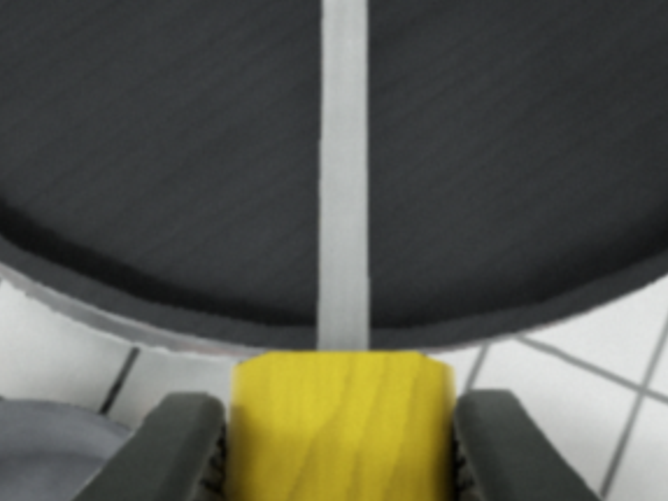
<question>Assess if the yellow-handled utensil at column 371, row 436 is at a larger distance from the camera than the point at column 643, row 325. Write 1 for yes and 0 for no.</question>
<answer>0</answer>
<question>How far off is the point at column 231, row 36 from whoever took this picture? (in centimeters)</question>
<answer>19.6 centimeters</answer>
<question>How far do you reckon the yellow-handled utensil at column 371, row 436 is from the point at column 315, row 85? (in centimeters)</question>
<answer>9.9 centimeters</answer>
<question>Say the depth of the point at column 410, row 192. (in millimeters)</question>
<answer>191 millimeters</answer>
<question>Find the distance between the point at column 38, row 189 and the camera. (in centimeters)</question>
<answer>19.1 centimeters</answer>
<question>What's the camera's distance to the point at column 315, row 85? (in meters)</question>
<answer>0.195 meters</answer>
